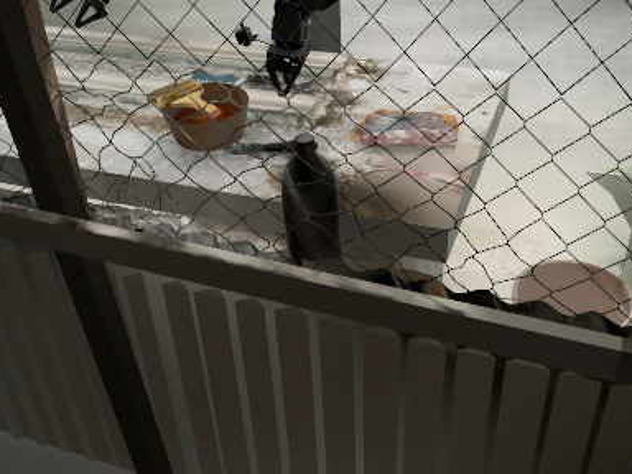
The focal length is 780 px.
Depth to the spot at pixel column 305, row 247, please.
Its depth is about 4.2 feet.
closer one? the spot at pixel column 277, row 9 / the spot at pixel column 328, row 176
Looks like the spot at pixel column 328, row 176.
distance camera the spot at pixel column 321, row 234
4.1 feet.
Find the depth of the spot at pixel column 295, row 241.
Approximately 4.2 feet.
